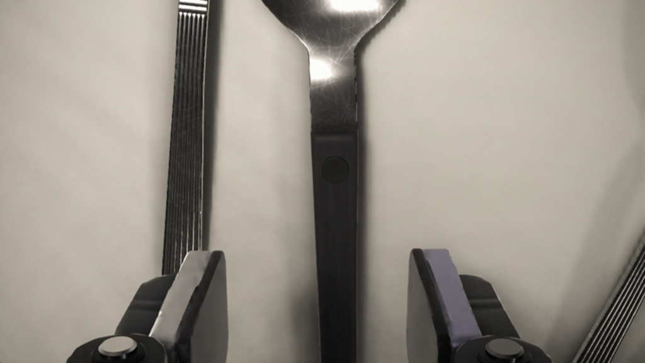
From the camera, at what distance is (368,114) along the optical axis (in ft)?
0.62

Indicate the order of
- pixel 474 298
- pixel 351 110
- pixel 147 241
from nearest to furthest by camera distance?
pixel 474 298 → pixel 351 110 → pixel 147 241

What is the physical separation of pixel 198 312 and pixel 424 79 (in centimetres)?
10.2

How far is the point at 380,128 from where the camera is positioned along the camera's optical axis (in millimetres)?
189

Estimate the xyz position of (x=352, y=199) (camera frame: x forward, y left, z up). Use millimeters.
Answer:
(182, -8, -5)

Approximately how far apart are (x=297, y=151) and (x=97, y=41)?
5.9 cm

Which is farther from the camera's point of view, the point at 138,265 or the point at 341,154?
the point at 138,265

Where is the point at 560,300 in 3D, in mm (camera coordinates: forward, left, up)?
(202, -67, -34)

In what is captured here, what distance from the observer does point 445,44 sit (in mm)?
183

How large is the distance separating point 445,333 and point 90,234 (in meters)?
0.13

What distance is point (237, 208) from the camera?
0.642ft

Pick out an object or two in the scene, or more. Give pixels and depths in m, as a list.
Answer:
- spoon (329, 74): 0.176 m

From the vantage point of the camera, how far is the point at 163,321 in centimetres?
10.3

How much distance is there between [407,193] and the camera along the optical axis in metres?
0.19

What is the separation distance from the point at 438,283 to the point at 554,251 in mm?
95

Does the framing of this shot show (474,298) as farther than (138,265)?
No

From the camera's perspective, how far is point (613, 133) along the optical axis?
18.9 centimetres

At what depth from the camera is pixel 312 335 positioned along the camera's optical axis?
8.11 inches
